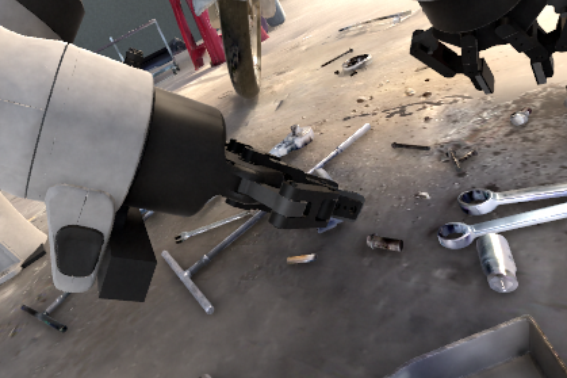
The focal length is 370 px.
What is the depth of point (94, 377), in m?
0.367
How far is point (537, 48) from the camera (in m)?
0.323
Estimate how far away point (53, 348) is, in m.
0.436
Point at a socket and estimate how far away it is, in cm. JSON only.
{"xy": [500, 271], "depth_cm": 25.8}
